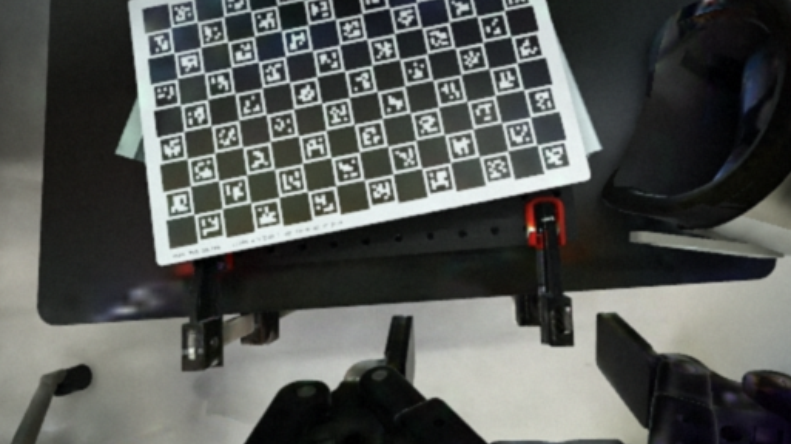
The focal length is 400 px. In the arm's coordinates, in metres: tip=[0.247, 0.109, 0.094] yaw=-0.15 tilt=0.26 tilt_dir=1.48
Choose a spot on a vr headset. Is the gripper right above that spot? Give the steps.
Vr headset: at (790, 134)
Where the gripper would land: (467, 287)
Error right in the image ≈ 0.182 m
Error up in the image ≈ 0.092 m
Image right, in the arm's axes = (cos(yaw), sin(yaw)) = (cos(-0.15), sin(-0.15)) = (0.989, -0.149)
Image up, in the arm's axes = (-sin(yaw), cos(yaw)) = (0.149, 0.989)
Move = error right · image right + error up · image up = 0.182 · (0.989, -0.149) + 0.092 · (0.149, 0.989) = (0.194, 0.064) m
Target = tip + move = (0.247, 0.109) + (0.194, 0.064) = (0.441, 0.173) m
Distance to move = √(0.194² + 0.064²) = 0.204 m
Lined up (within 0.02 m)? 0.204 ≥ 0.02, so no
